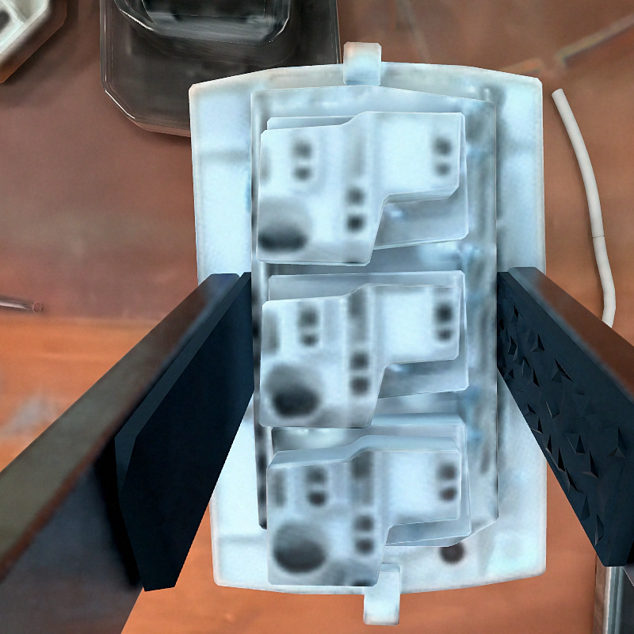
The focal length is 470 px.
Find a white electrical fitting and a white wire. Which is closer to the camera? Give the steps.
White electrical fitting: at (345, 481), depth ≈ 7.7 cm
White wire: at (563, 108), depth ≈ 14.9 cm
Depths: 7.7 < 14.9
Closer to the camera: white electrical fitting
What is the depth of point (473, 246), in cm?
8.9
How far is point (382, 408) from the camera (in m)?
0.091
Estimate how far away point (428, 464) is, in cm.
7.7
